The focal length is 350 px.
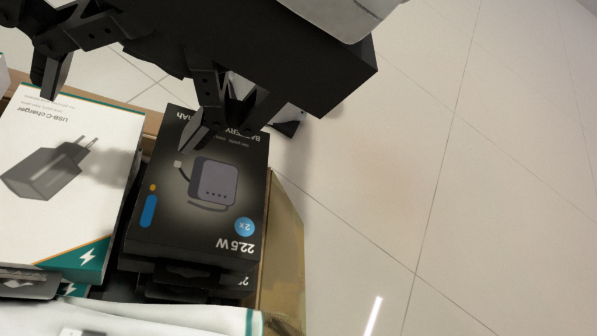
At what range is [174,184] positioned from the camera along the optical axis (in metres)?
0.275

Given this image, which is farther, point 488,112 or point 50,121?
point 488,112

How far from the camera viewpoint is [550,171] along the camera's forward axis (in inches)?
44.94

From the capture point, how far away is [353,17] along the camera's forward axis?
75mm

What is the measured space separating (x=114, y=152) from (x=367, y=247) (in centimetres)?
48.3

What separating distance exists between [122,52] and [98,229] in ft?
1.616

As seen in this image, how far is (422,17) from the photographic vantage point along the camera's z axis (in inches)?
53.35

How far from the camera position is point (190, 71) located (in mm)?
183

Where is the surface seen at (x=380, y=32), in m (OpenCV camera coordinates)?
(0.264, -0.434, 1.132)

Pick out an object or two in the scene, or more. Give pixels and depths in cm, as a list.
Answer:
- battery box (192, 212): 26.9 cm

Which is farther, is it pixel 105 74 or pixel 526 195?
pixel 526 195

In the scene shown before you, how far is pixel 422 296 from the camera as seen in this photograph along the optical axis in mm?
651

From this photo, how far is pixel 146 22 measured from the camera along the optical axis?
86 millimetres

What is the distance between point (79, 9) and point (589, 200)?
1.462m

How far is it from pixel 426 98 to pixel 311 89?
102.6cm

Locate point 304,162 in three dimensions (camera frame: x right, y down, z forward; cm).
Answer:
(1.1, -1.1, 69.6)

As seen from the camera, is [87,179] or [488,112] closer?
[87,179]

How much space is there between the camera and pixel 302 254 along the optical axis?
47.7cm
